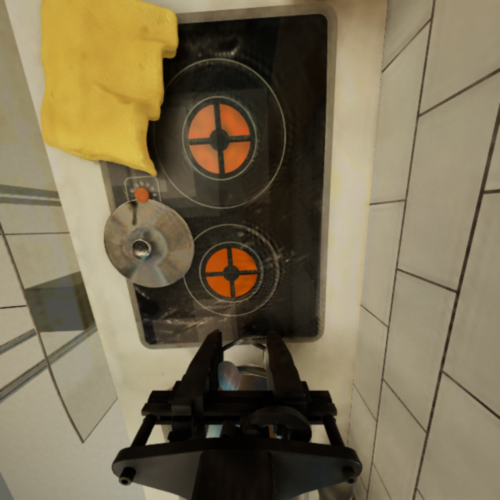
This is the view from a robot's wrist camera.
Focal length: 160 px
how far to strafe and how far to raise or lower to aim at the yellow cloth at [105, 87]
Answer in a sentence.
To line the gripper up with the yellow cloth, it should move 9.8 cm left and 19.1 cm up.
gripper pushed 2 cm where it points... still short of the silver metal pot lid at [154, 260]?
Yes
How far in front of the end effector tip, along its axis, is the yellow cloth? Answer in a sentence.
Along the tool axis, the yellow cloth sits beyond the tool tip by 2.6 cm.
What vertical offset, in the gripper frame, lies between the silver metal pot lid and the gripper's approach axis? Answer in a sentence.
Looking through the wrist camera, the vertical separation between the gripper's forward line and the silver metal pot lid is 6.1 cm up.
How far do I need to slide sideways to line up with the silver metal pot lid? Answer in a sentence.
To line the gripper up with the silver metal pot lid, it needs to move 8.2 cm left.
